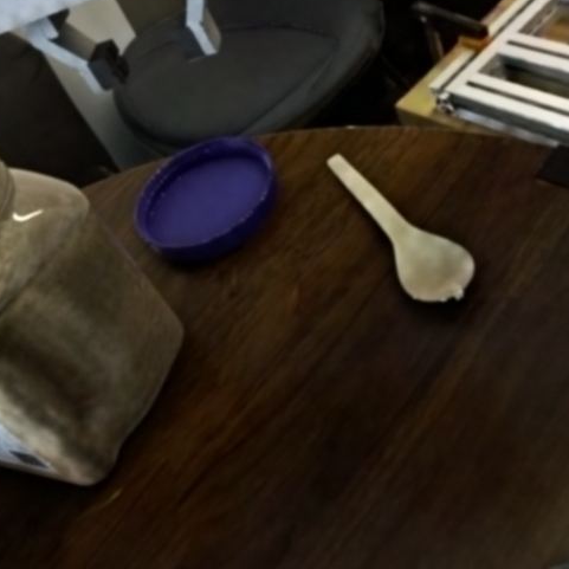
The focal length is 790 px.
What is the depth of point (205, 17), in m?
0.352
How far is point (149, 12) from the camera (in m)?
2.049
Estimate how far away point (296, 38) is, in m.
1.823
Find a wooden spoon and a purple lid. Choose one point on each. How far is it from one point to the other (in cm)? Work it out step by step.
Wooden spoon: at (445, 260), depth ~ 41.3 cm
Purple lid: at (224, 172), depth ~ 52.6 cm
Offset across the image ~ 13.9 cm
Depth offset = 52.6 - 41.3 = 11.3 cm
Total distance = sqrt(offset across the image**2 + depth offset**2) = sqrt(13.9**2 + 11.3**2) = 17.9 cm
